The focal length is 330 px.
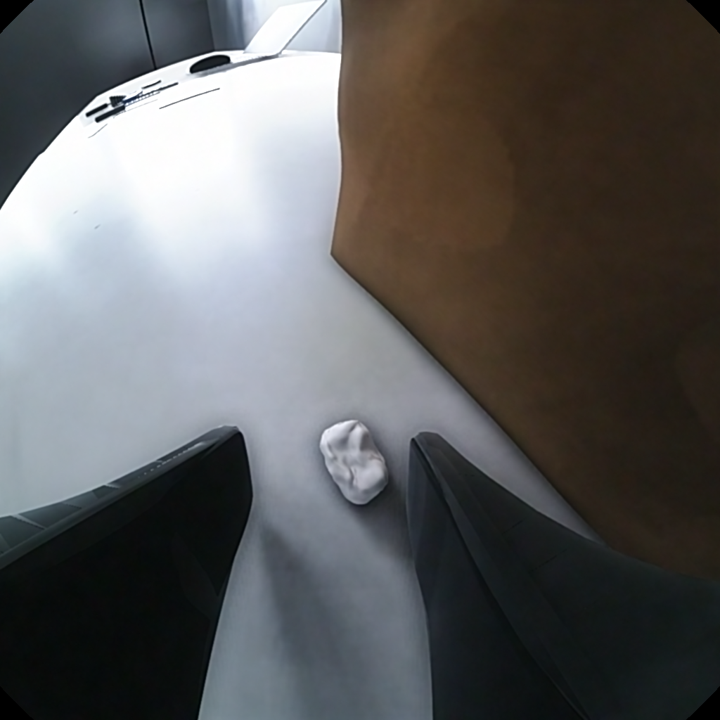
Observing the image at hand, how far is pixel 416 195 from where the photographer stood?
0.08 metres

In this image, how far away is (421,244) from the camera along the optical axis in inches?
3.40

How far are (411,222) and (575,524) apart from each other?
0.10 meters

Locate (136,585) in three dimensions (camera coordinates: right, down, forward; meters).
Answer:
(-0.028, 0.028, 0.029)

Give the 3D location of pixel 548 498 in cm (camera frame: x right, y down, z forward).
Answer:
(5.4, 4.0, 8.0)

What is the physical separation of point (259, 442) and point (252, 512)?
0.067ft

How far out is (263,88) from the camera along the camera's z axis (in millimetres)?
332

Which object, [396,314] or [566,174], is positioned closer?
[566,174]

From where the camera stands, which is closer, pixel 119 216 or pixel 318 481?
pixel 318 481

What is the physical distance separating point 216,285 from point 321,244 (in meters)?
0.05

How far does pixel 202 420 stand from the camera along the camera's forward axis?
0.09 metres

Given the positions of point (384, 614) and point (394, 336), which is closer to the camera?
point (384, 614)

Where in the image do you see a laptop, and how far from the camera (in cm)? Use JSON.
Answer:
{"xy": [280, 30], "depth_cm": 54.9}

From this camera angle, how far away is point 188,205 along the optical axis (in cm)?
16.0

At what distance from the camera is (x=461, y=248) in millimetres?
74

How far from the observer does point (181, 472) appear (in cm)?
4.5

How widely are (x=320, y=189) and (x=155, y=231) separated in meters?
0.09

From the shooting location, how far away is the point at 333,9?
0.90 m
